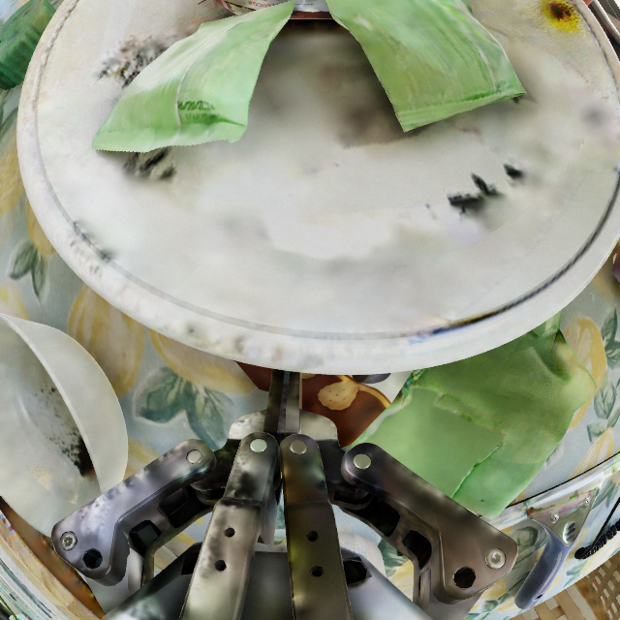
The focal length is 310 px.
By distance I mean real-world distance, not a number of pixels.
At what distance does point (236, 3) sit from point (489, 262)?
0.19m

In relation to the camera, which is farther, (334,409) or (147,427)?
(147,427)

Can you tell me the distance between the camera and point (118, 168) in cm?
12.1

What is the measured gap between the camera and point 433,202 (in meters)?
0.14

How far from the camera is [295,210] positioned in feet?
0.46

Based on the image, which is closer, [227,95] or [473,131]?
[227,95]

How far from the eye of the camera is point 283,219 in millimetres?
139

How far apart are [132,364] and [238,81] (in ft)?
0.53

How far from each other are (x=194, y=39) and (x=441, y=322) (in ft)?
0.61

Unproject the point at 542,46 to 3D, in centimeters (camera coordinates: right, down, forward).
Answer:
(14.5, -16.4, 10.7)

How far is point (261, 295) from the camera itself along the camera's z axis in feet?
0.36

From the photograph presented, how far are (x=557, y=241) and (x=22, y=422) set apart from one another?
34.5 centimetres

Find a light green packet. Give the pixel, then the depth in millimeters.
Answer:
(211, 71), 102 millimeters

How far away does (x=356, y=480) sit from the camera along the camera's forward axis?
77 millimetres

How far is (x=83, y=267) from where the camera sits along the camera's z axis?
3.55 inches

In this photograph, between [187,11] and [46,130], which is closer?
[46,130]

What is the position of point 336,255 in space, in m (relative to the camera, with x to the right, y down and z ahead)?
(0.011, -0.023, 0.130)

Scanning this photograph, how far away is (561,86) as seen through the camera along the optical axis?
0.11 m
